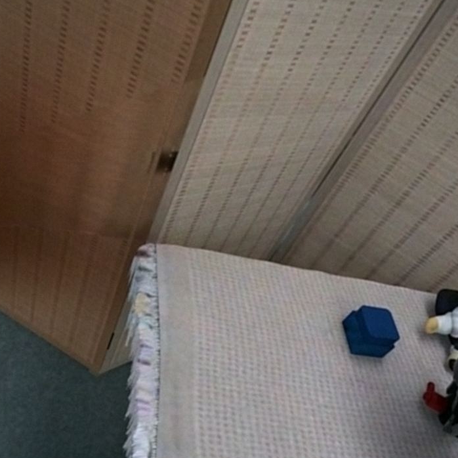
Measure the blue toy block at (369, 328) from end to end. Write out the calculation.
Physical span ~ 9.3 cm
Opposite edges: (363, 305), (378, 357)
Span in the image = sqrt((378 - 363)**2 + (357 - 305)**2) = 54 px
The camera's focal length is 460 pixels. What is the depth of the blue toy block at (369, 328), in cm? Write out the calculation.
Depth = focal length * physical span / span in the image = 460 * 9.3 / 54 = 79.2 cm
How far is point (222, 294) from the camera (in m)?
0.769
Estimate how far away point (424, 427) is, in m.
0.717
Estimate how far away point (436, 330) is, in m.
0.826
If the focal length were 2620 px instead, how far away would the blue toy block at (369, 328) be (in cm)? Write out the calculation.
Depth = focal length * physical span / span in the image = 2620 * 9.3 / 54 = 451.2 cm
